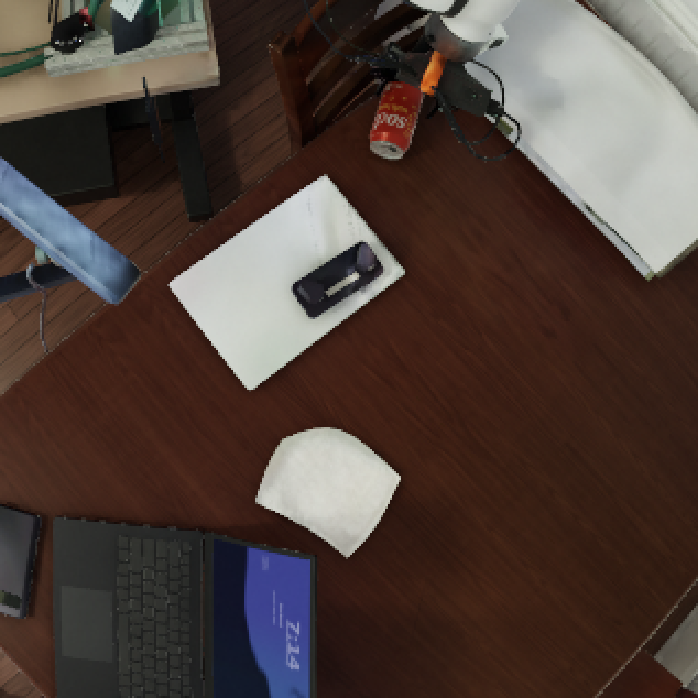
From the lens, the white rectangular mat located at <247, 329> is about 41.0 in away.
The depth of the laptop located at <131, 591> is 38.0 in.
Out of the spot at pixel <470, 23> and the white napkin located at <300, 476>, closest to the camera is the spot at pixel <470, 23>.
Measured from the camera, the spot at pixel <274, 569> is 34.9 in away.
